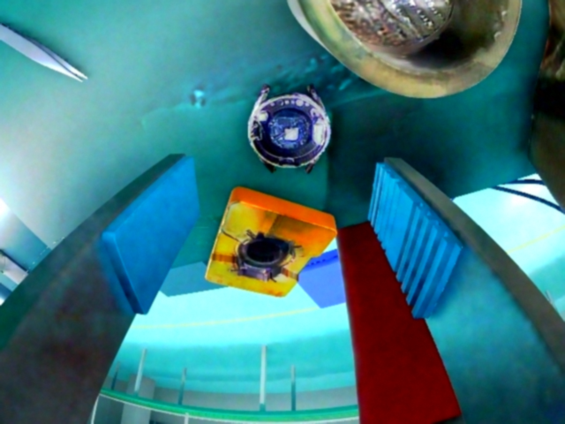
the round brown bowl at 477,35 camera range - 2.9 inches
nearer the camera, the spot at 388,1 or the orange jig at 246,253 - The spot at 388,1
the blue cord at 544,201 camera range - 6.7 inches
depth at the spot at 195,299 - 68.4 inches
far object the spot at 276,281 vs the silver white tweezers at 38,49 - The spot at 276,281
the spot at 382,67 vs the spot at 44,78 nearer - The spot at 382,67
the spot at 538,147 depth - 4.7 inches
